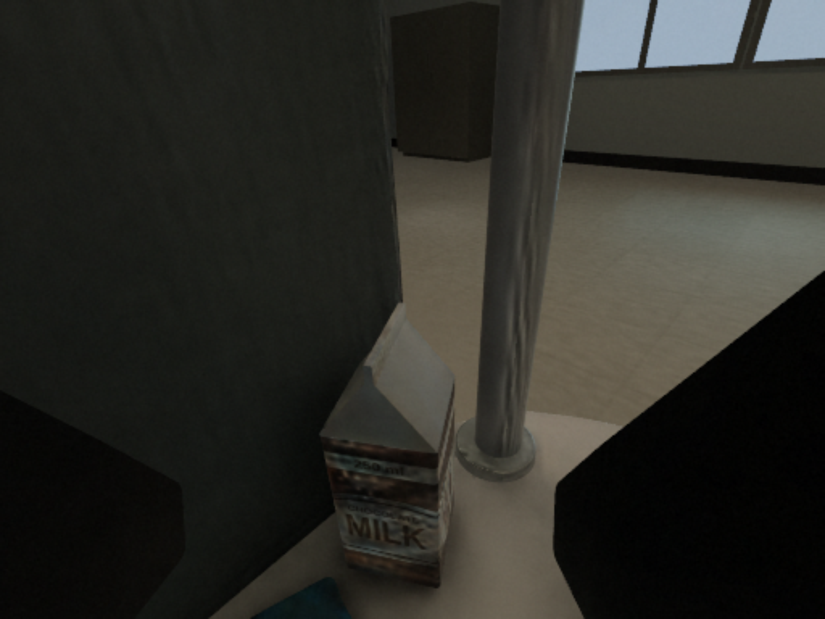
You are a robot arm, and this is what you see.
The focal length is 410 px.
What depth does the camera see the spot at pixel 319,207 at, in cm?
13.4
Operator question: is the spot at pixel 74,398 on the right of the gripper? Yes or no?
No
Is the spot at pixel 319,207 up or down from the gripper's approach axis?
up
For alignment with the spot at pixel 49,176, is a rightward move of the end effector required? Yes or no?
No
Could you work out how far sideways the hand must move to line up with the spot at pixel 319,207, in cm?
left by 2.3
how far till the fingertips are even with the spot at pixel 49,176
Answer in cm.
2.7
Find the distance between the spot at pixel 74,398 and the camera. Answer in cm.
10.0
